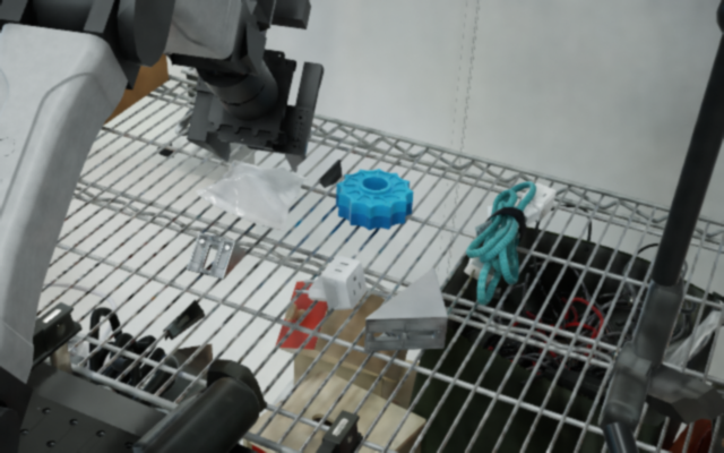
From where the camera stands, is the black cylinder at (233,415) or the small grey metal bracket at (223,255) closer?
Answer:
black cylinder
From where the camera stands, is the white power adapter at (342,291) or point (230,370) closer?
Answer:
point (230,370)
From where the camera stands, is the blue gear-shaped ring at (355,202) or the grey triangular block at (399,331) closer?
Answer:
grey triangular block
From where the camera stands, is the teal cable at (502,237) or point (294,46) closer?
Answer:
teal cable at (502,237)
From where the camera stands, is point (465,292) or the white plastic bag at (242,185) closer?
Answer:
white plastic bag at (242,185)
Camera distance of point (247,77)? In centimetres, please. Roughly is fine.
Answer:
92
